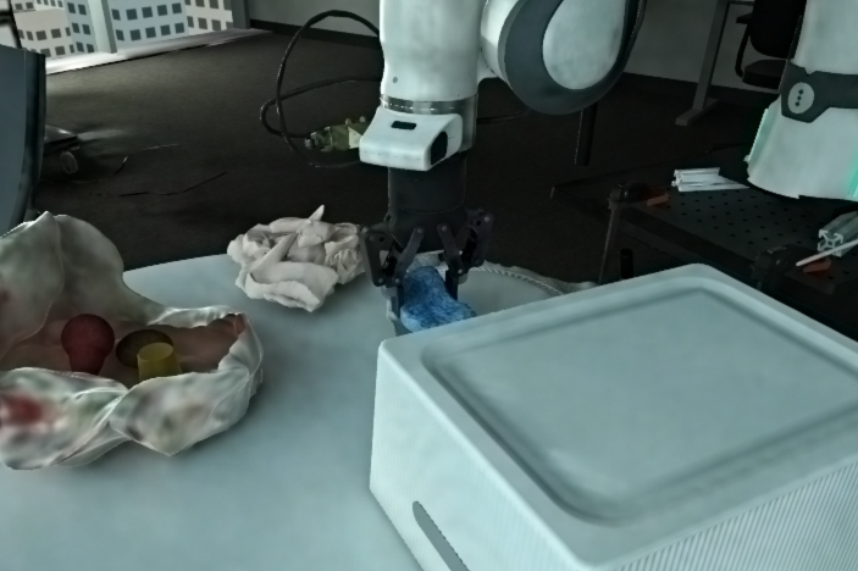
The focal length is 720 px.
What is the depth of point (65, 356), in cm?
84.3
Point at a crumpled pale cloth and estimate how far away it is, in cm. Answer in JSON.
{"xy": [278, 265], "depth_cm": 91.9}
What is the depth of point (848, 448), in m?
0.474
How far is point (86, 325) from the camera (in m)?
0.765
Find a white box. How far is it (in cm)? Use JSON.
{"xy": [769, 456], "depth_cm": 47.3}
